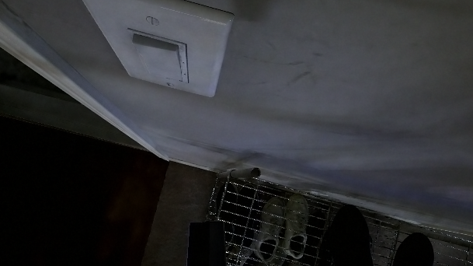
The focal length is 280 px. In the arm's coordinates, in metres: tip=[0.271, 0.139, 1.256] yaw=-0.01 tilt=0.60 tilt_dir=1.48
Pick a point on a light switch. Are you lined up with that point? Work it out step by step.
Light switch: pixel (195, 36)
Going straight down, the gripper lands at: (194, 184)
Offset right in the image ≈ -0.005 m
Offset up in the image ≈ 0.098 m
Image right, in the arm's axes = (cos(yaw), sin(yaw)) = (cos(-0.01), sin(-0.01)) = (1.000, -0.010)
Image up, in the arm's axes = (-sin(yaw), cos(yaw)) = (0.010, 1.000)
Move = offset right · image right + offset up · image up = -0.005 · (1.000, -0.010) + 0.098 · (0.010, 1.000) = (-0.004, 0.098) m
Target = tip + move = (0.271, 0.139) + (-0.004, 0.098) = (0.267, 0.237) m
Distance to move = √((-0.004)² + 0.098²) = 0.098 m
Lined up (within 0.02 m)? 0.098 ≥ 0.02, so no
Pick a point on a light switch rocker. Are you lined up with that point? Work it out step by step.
Light switch rocker: pixel (162, 54)
Going straight down, the gripper lands at: (194, 184)
Offset right in the image ≈ -0.025 m
Offset up in the image ≈ 0.099 m
Image right, in the arm's axes = (cos(yaw), sin(yaw)) = (cos(-0.01), sin(-0.01)) = (1.000, -0.010)
Image up, in the arm's axes = (-sin(yaw), cos(yaw)) = (0.010, 1.000)
Move = offset right · image right + offset up · image up = -0.025 · (1.000, -0.010) + 0.099 · (0.010, 1.000) = (-0.024, 0.099) m
Target = tip + move = (0.271, 0.139) + (-0.024, 0.099) = (0.247, 0.238) m
Distance to move = √((-0.024)² + 0.099²) = 0.102 m
Lined up (within 0.02 m)? 0.102 ≥ 0.02, so no
